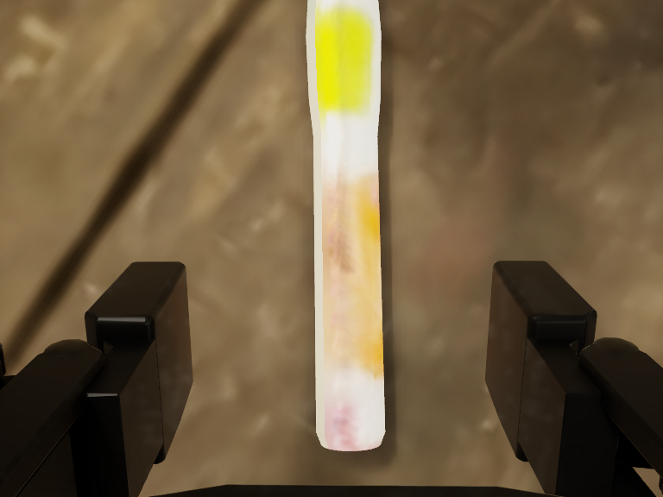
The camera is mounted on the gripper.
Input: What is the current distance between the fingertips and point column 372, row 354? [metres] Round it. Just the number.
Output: 0.04
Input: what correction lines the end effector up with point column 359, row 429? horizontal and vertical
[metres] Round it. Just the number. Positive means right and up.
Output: [0.00, -0.03]
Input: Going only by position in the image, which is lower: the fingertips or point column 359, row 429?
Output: point column 359, row 429
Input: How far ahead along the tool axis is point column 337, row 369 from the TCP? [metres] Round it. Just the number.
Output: 0.04
